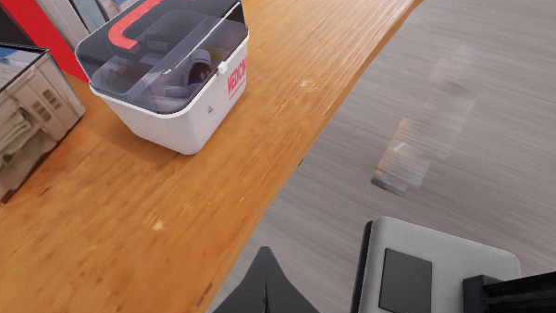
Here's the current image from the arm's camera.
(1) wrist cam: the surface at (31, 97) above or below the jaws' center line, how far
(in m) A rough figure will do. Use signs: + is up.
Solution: 0.04
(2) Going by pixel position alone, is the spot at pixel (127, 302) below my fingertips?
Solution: yes
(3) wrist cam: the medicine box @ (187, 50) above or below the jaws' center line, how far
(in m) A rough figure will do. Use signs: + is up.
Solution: 0.09
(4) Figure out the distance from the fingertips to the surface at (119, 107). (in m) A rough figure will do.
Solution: 0.34
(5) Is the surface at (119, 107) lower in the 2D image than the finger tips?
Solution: no
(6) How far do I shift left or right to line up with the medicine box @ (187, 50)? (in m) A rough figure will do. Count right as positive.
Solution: -0.09
